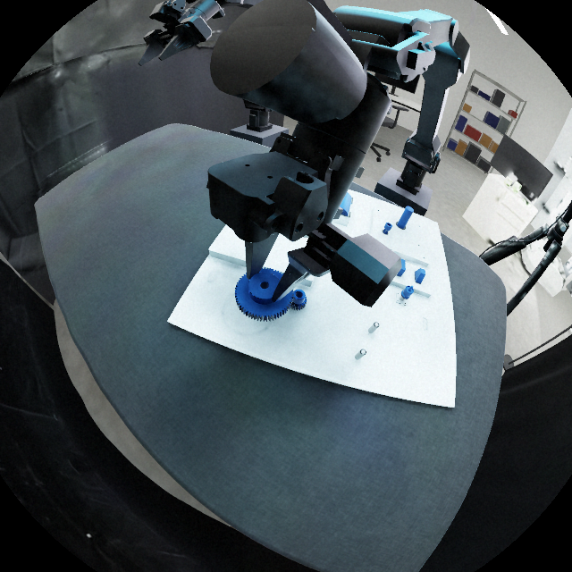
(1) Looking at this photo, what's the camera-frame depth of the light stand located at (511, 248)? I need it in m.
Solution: 0.405 m
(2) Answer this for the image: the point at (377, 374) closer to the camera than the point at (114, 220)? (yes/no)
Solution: yes
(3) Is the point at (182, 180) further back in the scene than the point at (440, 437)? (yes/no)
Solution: yes
